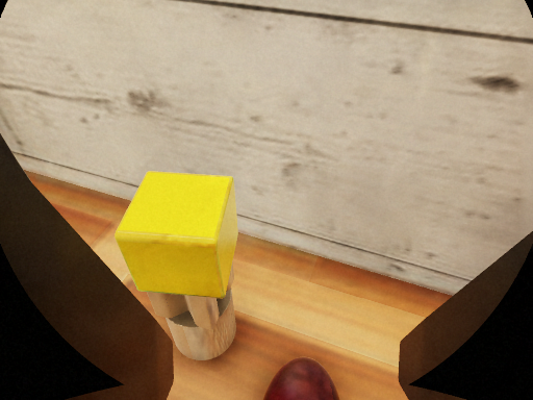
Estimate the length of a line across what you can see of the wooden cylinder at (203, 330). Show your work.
True span ≈ 2.7 cm
Endpoints: (176, 344), (235, 316)
Span in pixels = √((235 − 176)² + (344 − 316)²) = 65 px
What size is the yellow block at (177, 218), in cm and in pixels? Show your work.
True span ≈ 3.9 cm
Endpoints: (171, 293), (182, 173)
Span in pixels = √((182 − 171)² + (293 − 173)²) = 121 px
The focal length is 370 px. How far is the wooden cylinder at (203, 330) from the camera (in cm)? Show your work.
Distance from the camera = focal length × true span / span in pixels = 370 × 2.7 / 65 = 15.4 cm
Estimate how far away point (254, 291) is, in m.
0.186
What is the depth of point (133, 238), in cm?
10.3
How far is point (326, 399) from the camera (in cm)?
13.8
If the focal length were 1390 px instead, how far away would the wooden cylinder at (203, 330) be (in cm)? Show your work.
Distance from the camera = focal length × true span / span in pixels = 1390 × 2.7 / 65 = 57.7 cm
